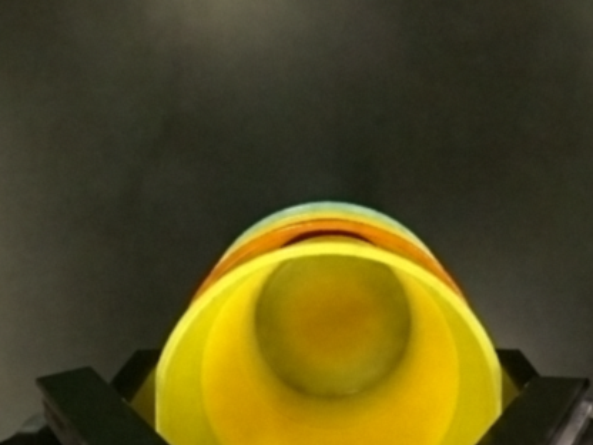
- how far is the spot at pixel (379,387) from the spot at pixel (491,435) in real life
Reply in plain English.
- Roughly 14.0 centimeters in a straight line.
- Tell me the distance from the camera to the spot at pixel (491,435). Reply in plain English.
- I'd estimate 10.3 centimeters.
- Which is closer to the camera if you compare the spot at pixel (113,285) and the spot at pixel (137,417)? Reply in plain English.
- Closer: the spot at pixel (137,417)
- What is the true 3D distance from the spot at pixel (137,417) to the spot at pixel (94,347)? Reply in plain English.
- Roughly 22.0 centimeters in a straight line.
